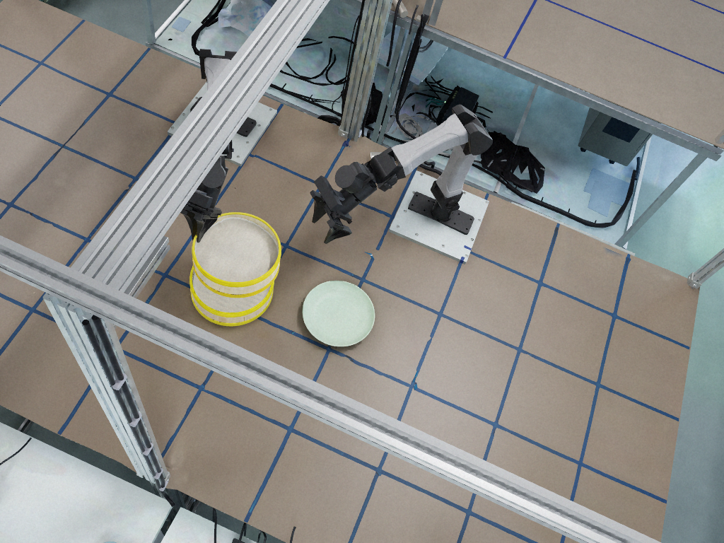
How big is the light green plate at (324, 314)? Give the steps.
True size ≈ 19.7 cm
Edges: (302, 313), (374, 313)
Size in pixels = 374 - 302 = 72 px
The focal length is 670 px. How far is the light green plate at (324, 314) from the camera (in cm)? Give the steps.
Depth = focal length · true size / size in pixels = 670 · 19.7 / 72 = 183.3 cm
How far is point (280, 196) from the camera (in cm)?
201.8
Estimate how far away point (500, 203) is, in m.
2.140
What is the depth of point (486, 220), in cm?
209.9
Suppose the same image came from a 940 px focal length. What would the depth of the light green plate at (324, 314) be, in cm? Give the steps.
Depth = focal length · true size / size in pixels = 940 · 19.7 / 72 = 257.2 cm
